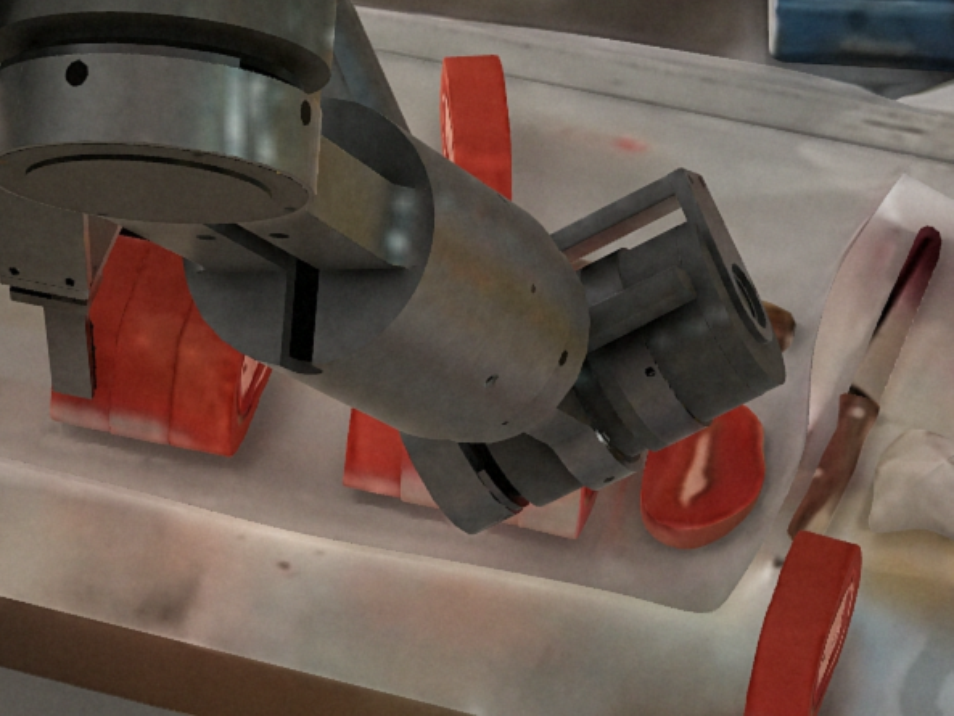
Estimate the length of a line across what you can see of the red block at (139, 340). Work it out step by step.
Physical size ≈ 3.0 cm
Opposite edges: (117, 337), (178, 347)
Size in the image = √((178 − 117)² + (347 − 337)²) = 62 px
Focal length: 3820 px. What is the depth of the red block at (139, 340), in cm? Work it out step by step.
Distance = focal length × physical size ÷ size in the image = 3820 × 3.0 ÷ 62 = 184.8 cm
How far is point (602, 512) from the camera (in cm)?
182.7
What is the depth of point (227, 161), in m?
1.192
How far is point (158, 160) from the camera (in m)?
1.192
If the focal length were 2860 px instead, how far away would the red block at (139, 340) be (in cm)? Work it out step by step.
Distance = focal length × physical size ÷ size in the image = 2860 × 3.0 ÷ 62 = 138.4 cm
